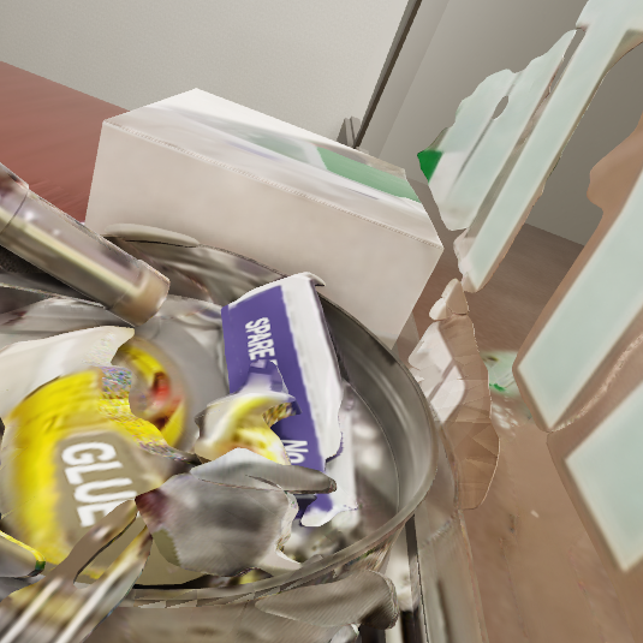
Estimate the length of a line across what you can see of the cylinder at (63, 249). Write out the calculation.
Actual size ~ 2.5 cm
Edge pixels: (48, 272), (82, 223)
Apparent size = sqrt((82 - 48)**2 + (272 - 223)**2) = 60 px
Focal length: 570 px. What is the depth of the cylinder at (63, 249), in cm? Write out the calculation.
Distance = focal length * actual size / apparent size = 570 * 2.5 / 60 = 23.8 cm
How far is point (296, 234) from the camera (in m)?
0.29
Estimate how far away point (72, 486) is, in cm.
16.7
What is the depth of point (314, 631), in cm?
16.8
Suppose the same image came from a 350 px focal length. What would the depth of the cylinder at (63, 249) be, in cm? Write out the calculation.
Distance = focal length * actual size / apparent size = 350 * 2.5 / 60 = 14.6 cm
